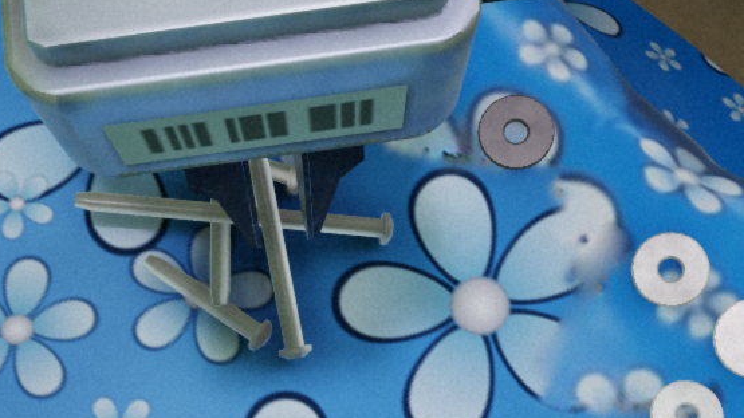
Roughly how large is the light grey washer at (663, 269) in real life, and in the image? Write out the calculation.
Actual span ≈ 1.8 cm
Endpoints: (631, 269), (710, 269)
Apparent span = 710 - 631 = 79 px
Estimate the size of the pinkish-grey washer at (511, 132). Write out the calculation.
Actual span ≈ 1.9 cm
Endpoints: (477, 132), (554, 132)
Apparent span = 554 - 477 = 77 px
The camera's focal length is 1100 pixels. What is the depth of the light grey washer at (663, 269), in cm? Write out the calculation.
Depth = focal length * actual span / apparent span = 1100 * 1.8 / 79 = 25.1 cm
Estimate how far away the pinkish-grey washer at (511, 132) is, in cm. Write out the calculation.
Depth = focal length * actual span / apparent span = 1100 * 1.9 / 77 = 27.1 cm
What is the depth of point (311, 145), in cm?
11.2
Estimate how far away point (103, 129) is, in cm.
10.0
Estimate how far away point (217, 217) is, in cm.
26.1
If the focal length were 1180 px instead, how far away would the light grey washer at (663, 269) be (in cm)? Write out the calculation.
Depth = focal length * actual span / apparent span = 1180 * 1.8 / 79 = 26.9 cm
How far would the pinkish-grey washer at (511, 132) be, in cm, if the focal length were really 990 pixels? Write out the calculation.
Depth = focal length * actual span / apparent span = 990 * 1.9 / 77 = 24.4 cm
